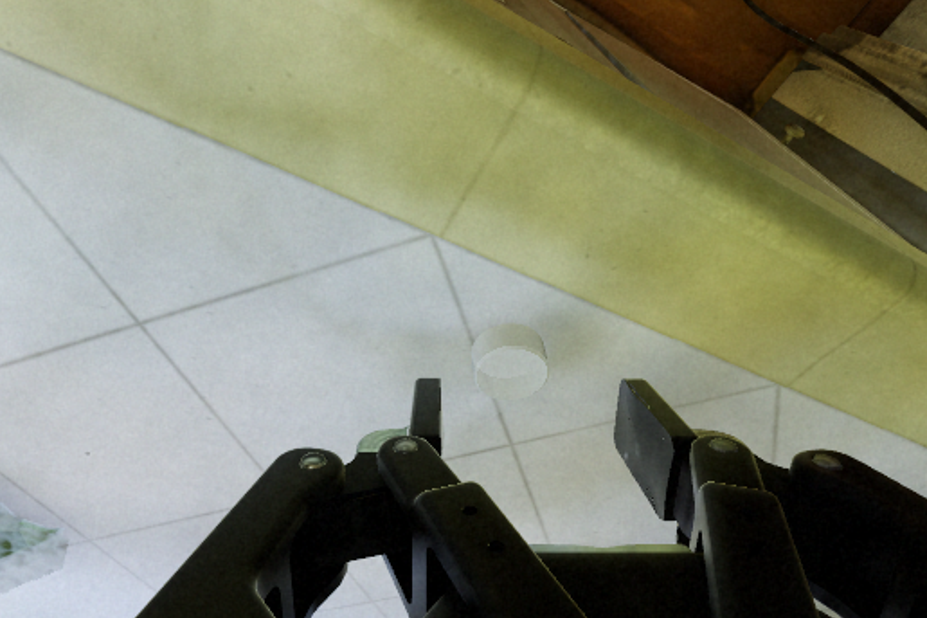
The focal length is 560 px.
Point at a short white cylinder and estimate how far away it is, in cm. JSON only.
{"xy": [501, 372], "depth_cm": 19.8}
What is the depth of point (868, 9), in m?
0.918
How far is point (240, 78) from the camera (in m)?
0.148
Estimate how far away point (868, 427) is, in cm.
24.0
